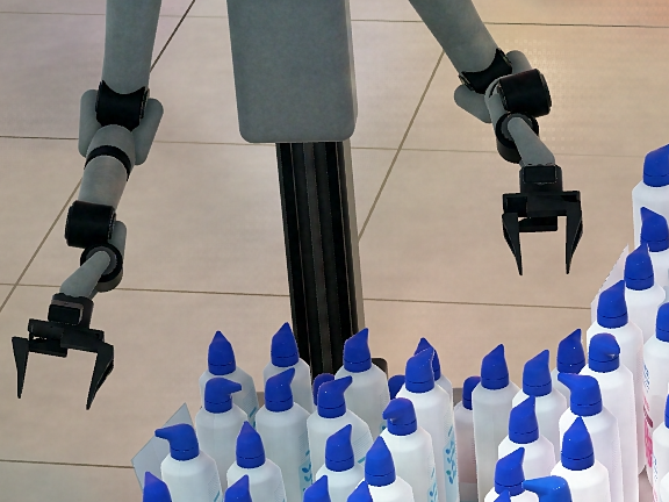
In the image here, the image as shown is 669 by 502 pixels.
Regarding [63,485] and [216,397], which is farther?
[63,485]

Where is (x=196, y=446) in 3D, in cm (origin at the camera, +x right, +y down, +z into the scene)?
(-17.1, 24.3, 409.6)

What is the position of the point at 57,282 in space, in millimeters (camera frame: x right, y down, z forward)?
(-513, 59, 6116)

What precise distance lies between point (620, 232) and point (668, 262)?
83.39 inches

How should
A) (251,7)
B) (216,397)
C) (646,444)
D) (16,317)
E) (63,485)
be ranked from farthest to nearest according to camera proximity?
(16,317), (63,485), (251,7), (216,397), (646,444)

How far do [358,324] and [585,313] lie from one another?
0.890m

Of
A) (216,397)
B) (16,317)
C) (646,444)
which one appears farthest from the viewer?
(16,317)

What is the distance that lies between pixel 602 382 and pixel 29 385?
219.5cm

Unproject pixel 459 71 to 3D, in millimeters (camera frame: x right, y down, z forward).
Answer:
(176, -253, 4654)

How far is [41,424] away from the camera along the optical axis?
18.586 feet

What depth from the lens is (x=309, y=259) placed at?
5.019 m

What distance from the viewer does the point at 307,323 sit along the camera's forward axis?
5.065 meters

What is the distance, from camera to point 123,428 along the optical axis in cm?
563.3

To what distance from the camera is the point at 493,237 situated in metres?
6.142

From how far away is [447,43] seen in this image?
15.167 feet

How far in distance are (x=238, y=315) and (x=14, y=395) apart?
45.2 cm

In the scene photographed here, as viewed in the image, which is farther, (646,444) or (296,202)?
(296,202)

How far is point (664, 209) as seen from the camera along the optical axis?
13.388 feet

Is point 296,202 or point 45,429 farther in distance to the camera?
point 45,429

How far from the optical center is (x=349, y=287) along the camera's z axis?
16.522ft

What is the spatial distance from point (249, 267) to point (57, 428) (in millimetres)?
621

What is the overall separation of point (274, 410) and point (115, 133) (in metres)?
0.640

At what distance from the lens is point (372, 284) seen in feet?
19.746
